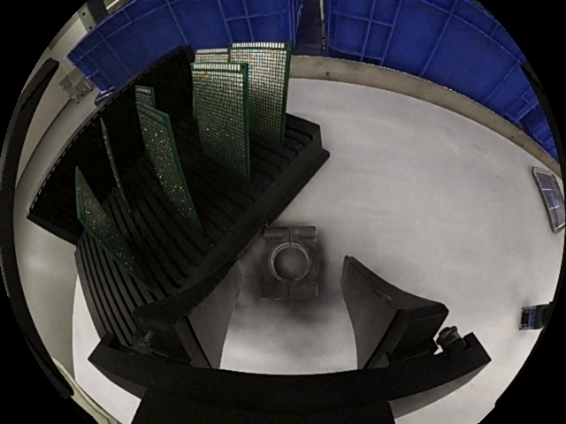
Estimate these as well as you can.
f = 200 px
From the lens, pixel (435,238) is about 140 millimetres away.
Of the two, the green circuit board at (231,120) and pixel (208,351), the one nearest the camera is pixel (208,351).
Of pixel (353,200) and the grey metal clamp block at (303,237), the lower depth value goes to the grey metal clamp block at (303,237).
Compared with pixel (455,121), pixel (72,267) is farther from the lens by 682 millimetres.
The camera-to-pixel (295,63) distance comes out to 217 millimetres.
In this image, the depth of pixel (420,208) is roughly 152 millimetres.
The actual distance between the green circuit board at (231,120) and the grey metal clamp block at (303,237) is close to 90 millimetres.
